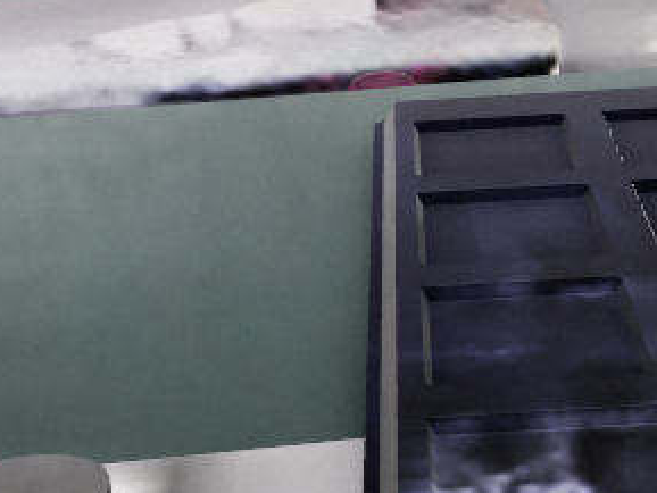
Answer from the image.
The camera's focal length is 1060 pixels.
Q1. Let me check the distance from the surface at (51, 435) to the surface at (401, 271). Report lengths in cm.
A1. Roughly 10.9 cm.

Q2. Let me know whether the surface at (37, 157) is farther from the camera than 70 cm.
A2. no

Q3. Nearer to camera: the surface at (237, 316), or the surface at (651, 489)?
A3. That would be the surface at (651, 489).

